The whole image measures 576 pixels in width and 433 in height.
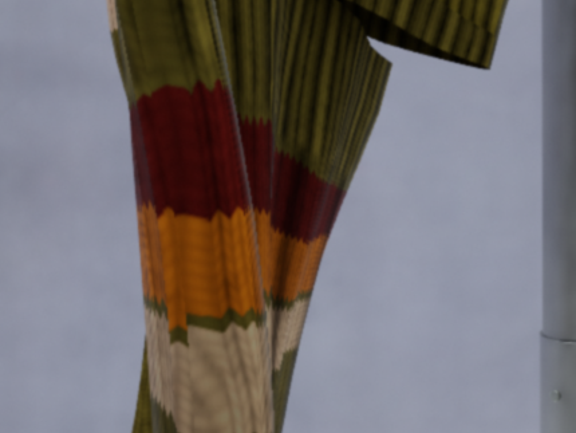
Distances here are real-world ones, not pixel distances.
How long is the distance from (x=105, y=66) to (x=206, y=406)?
50.3 cm

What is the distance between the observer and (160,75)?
6.2 cm

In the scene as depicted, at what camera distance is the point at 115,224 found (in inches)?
22.00

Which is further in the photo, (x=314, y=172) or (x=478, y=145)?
(x=478, y=145)

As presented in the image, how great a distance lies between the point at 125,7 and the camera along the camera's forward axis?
0.204ft

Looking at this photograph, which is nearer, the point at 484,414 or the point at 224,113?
the point at 224,113

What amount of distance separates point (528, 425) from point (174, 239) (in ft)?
2.175

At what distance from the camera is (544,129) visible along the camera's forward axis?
305 millimetres

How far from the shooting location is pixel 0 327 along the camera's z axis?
546 mm

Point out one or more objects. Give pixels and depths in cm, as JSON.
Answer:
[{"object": "olive striped sock", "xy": [290, 71], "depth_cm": 8.9}]

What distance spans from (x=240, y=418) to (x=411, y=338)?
0.583m

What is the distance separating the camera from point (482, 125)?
0.629 m

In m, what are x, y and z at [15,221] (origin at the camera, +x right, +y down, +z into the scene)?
(-0.166, 0.003, 0.540)

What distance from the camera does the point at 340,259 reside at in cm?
61.0

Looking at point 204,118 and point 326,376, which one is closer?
point 204,118

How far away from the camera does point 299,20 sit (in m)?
0.088

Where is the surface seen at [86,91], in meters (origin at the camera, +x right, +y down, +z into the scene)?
(-0.122, -0.075, 0.542)

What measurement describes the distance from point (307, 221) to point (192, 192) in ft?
0.117
